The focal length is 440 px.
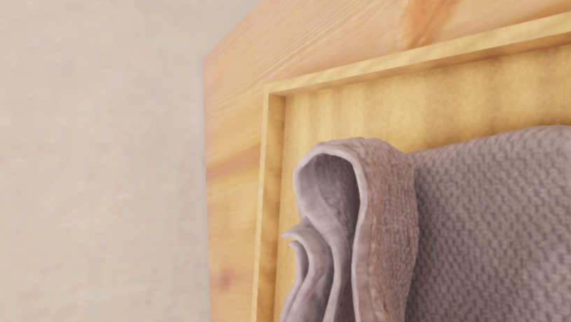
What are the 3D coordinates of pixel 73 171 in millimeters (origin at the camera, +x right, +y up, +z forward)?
(-228, -12, 490)

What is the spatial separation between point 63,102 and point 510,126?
0.46 m

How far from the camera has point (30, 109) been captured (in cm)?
47.9

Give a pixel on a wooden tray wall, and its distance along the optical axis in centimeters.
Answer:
(267, 290), 36.7 centimeters

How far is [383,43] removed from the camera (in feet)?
0.96

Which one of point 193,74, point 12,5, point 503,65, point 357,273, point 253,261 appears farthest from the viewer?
point 193,74

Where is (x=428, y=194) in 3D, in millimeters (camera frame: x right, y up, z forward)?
(73, -17, 223)

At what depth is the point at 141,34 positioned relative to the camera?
0.56 meters

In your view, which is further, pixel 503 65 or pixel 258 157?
pixel 258 157

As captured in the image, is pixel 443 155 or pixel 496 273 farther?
pixel 443 155

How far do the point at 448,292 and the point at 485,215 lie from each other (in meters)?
0.04

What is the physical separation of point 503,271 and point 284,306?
0.11 meters

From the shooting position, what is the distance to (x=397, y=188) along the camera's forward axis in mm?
182

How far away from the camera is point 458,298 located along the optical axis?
20.6cm

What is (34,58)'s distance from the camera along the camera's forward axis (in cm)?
49.0

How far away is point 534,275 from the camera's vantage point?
17.4cm

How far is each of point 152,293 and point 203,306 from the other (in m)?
0.07

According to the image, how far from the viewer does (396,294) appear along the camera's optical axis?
0.20m
